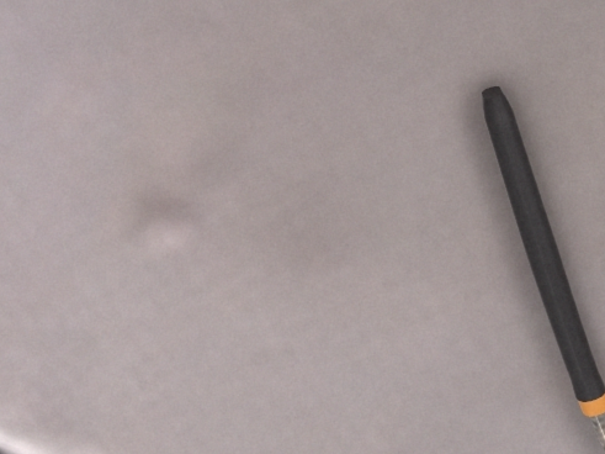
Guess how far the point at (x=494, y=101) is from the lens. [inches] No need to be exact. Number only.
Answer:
15
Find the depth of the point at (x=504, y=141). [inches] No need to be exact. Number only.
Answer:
15
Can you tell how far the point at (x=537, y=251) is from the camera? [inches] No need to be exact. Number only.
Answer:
16
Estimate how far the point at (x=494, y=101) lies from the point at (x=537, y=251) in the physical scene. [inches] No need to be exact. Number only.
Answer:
2
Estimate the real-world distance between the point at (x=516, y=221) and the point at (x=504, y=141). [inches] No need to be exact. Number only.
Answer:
1
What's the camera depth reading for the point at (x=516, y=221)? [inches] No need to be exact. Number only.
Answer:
16
